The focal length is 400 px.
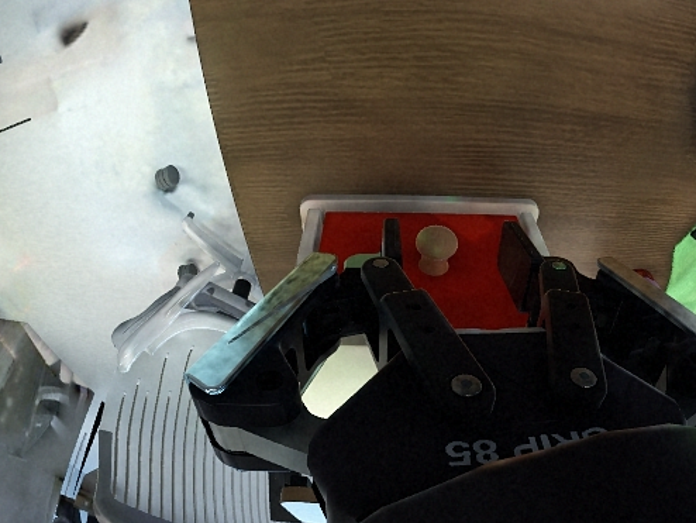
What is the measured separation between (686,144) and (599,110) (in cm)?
7.8

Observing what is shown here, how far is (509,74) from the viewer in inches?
7.03

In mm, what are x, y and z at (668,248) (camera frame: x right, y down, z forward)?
(254, -7, 250)

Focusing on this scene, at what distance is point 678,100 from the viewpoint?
169 millimetres

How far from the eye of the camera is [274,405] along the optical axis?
75mm

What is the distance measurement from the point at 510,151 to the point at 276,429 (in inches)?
7.71

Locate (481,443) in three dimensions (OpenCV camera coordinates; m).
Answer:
(0.024, 0.033, 0.066)

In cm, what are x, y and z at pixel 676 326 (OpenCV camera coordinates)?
(8.9, 1.9, 8.3)

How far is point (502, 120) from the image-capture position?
197mm

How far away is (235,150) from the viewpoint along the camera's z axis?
0.22 meters

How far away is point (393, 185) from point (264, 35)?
0.11 meters

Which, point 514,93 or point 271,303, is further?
point 514,93

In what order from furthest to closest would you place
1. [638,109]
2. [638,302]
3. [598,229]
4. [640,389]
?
[598,229] > [638,109] > [638,302] > [640,389]

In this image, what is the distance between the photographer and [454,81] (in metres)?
0.18

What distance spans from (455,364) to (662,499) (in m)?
0.05

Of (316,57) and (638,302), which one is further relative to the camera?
(316,57)

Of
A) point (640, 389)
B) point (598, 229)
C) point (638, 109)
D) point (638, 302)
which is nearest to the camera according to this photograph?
point (640, 389)

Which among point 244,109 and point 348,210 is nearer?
point 244,109

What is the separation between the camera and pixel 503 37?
16.5 cm

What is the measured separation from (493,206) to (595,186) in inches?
2.81

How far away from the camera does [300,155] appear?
223 millimetres

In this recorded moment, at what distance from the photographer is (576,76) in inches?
6.82

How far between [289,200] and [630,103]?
0.21 meters
